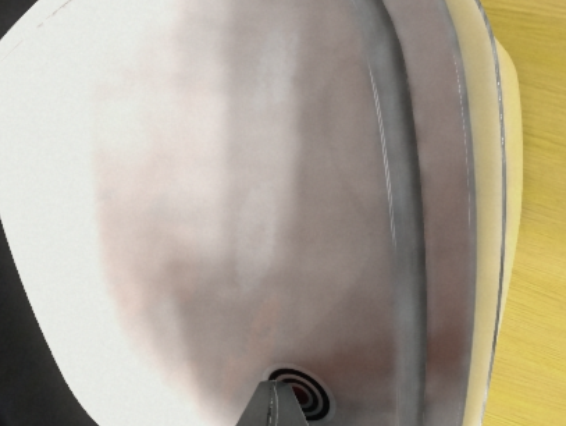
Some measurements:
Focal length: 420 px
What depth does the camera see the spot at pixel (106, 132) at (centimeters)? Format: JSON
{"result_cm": 9.6}
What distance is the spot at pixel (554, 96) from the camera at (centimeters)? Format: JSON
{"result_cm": 26.6}
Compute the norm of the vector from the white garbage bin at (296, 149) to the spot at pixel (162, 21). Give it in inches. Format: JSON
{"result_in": 1.6}
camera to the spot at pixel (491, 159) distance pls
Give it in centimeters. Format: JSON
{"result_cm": 7.5}
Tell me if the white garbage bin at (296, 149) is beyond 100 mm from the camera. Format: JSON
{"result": false}
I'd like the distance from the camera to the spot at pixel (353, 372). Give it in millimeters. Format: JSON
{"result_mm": 79}
